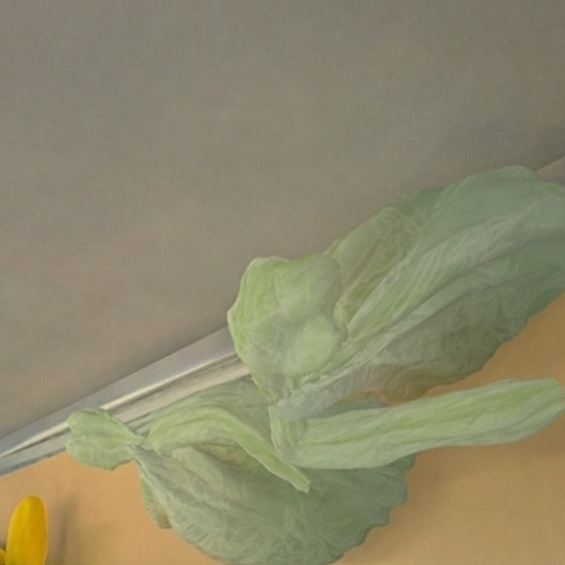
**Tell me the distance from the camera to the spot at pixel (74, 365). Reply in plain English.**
0.703 metres or so.

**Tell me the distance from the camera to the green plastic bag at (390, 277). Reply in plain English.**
0.342 metres or so.

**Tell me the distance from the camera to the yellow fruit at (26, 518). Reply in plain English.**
0.686 metres or so.

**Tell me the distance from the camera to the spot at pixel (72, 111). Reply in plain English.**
0.347 metres or so.

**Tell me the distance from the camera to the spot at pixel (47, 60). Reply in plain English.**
0.315 metres or so.

